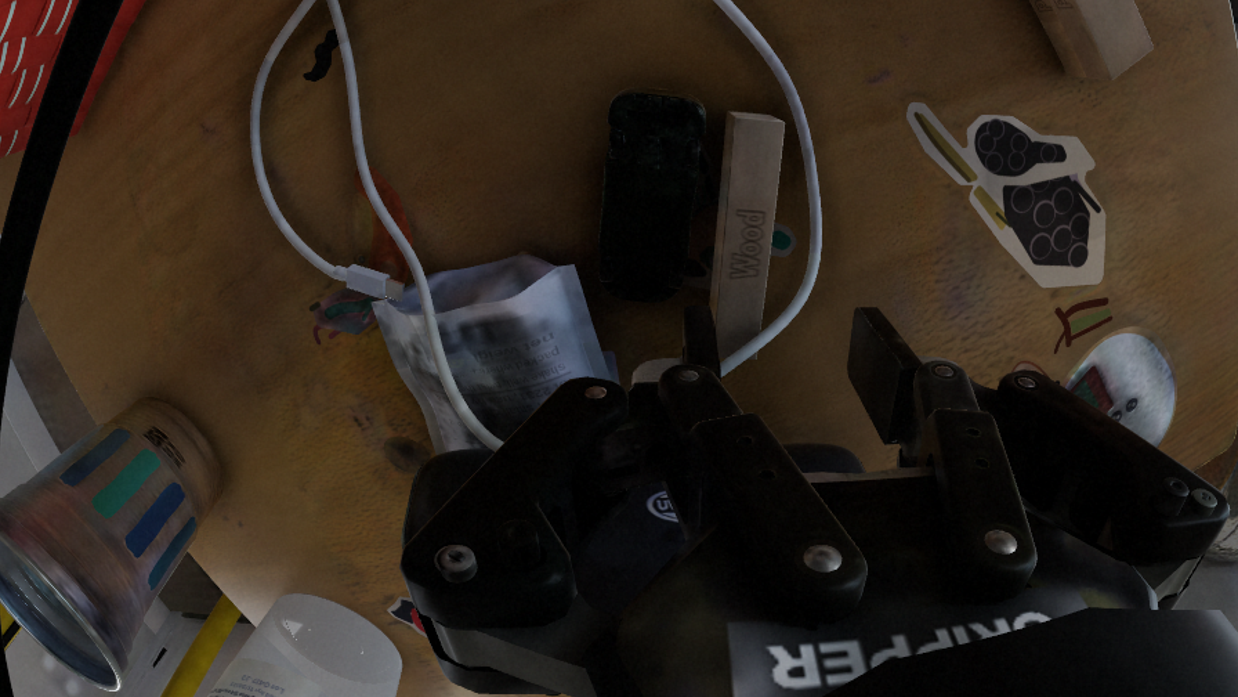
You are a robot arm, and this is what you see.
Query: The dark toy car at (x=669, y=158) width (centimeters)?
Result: 2.7 cm.
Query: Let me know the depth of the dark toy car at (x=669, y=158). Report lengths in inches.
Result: 6.8 in.
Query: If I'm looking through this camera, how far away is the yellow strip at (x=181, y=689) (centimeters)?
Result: 79.7 cm.
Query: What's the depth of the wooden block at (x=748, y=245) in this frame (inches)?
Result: 7.1 in.
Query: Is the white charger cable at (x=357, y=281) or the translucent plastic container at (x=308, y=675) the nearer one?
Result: The white charger cable.
